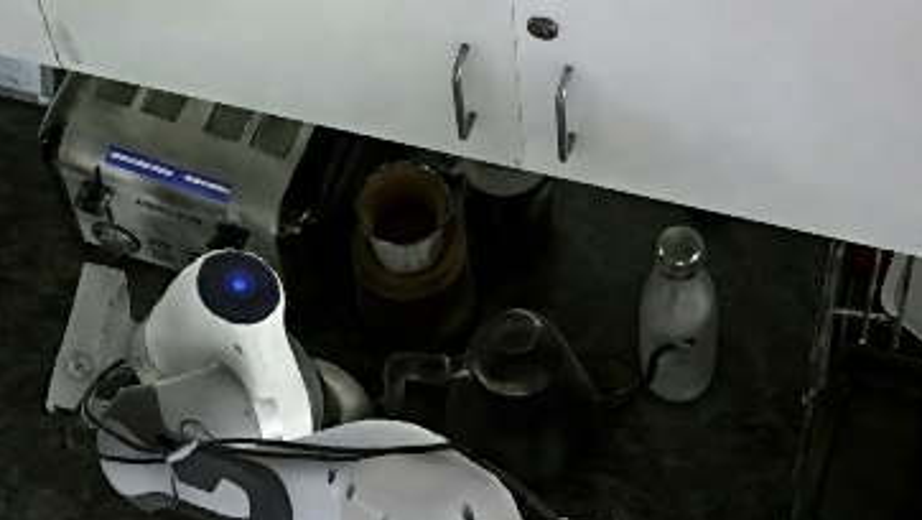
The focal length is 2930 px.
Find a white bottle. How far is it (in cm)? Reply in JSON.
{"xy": [688, 302], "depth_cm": 259.9}
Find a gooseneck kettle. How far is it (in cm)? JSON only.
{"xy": [541, 462], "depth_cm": 270.4}
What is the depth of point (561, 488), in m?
2.75
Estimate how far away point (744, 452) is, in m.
2.74
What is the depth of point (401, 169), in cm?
269.1
